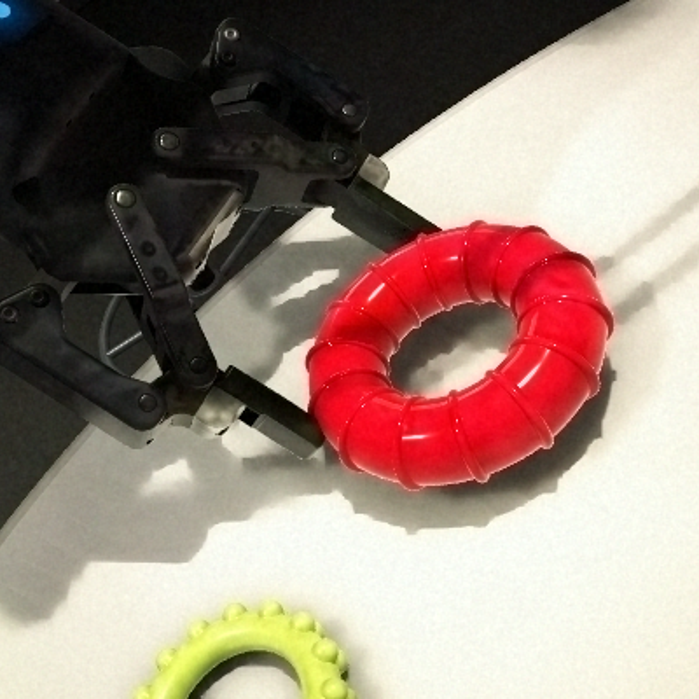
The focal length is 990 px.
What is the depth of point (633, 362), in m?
0.295
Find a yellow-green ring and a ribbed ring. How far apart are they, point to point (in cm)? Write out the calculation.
Yellow-green ring: at (308, 647), depth ≈ 26.6 cm
Ribbed ring: at (357, 416), depth ≈ 28.6 cm
Difference in the image plane ≈ 6.2 cm
Depth difference = 28.6 − 26.6 = 2.0 cm
Distance = √(difference in the image plane² + depth difference²) = √(6.2² + 2.0²) = 6.5 cm
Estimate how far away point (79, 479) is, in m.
0.375
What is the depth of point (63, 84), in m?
0.291
